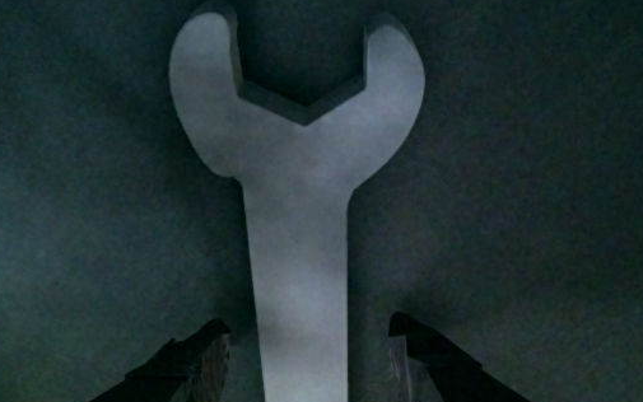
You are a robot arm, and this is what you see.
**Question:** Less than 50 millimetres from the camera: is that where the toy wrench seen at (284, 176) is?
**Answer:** Nope.

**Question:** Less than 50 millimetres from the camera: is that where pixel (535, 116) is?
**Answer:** Nope.

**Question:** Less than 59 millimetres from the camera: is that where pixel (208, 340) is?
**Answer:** Nope.

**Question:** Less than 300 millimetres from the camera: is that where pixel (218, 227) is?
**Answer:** Yep.

